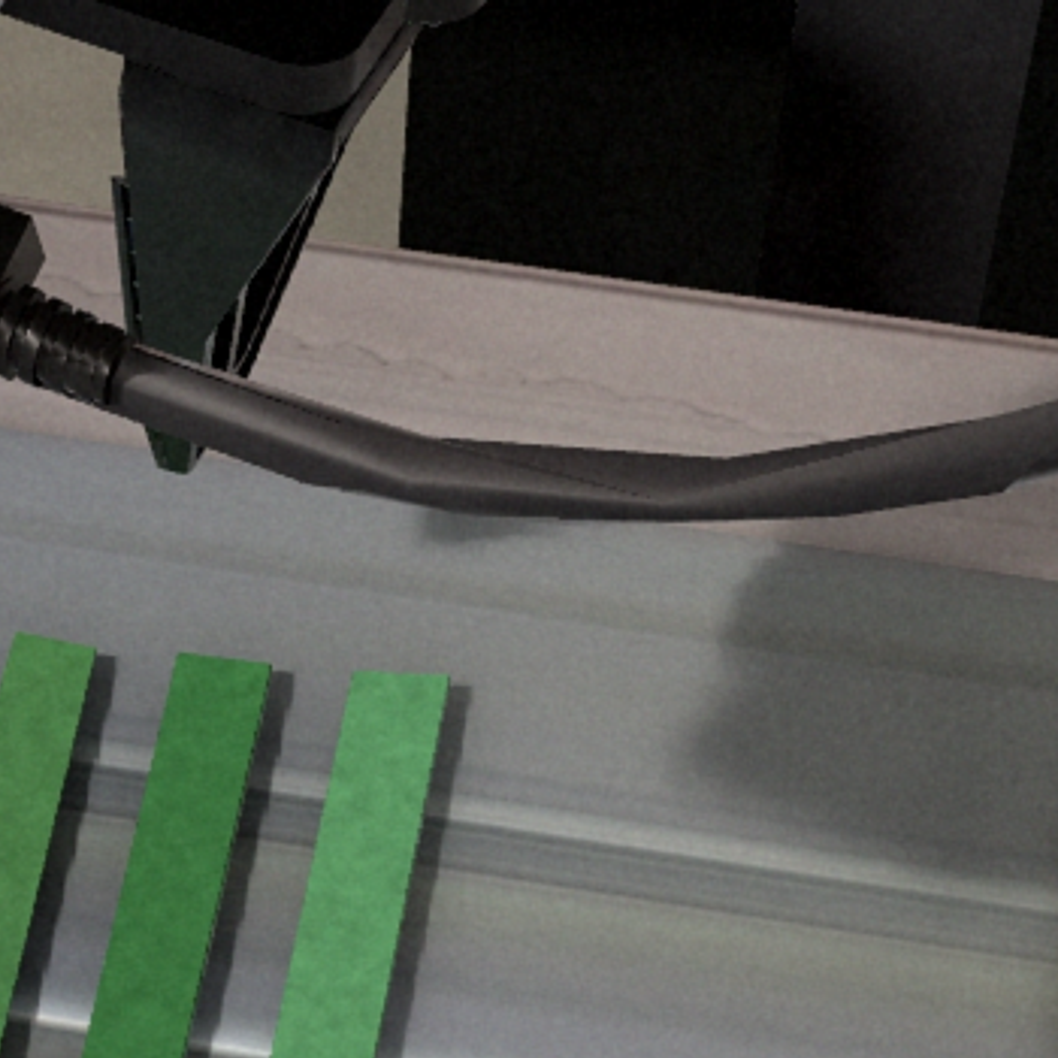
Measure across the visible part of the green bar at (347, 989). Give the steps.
True size ≈ 1.1 cm
Opposite edges: (287, 978), (386, 997)
Size in pixels = √((386 - 287)² + (997 - 978)²) = 101 px
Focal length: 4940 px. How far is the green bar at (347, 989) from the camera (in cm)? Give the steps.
Distance = focal length × true size / size in pixels = 4940 × 1.1 / 101 = 53.8 cm
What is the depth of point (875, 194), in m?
0.909
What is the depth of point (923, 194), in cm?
90.6
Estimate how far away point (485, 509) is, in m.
0.385
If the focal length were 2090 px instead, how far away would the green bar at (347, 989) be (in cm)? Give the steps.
Distance = focal length × true size / size in pixels = 2090 × 1.1 / 101 = 22.8 cm
